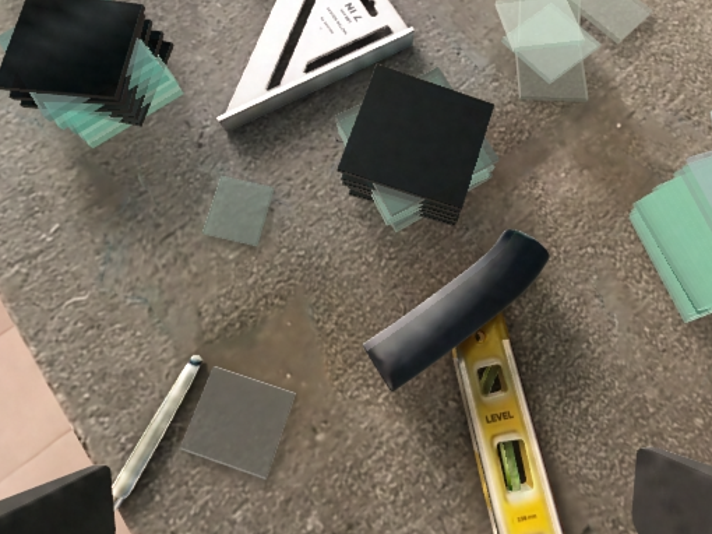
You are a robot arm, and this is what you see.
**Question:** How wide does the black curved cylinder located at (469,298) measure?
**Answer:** 0.038 m.

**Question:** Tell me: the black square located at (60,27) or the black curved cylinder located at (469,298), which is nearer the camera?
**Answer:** The black curved cylinder.

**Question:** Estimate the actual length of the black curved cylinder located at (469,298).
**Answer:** 0.145 m.

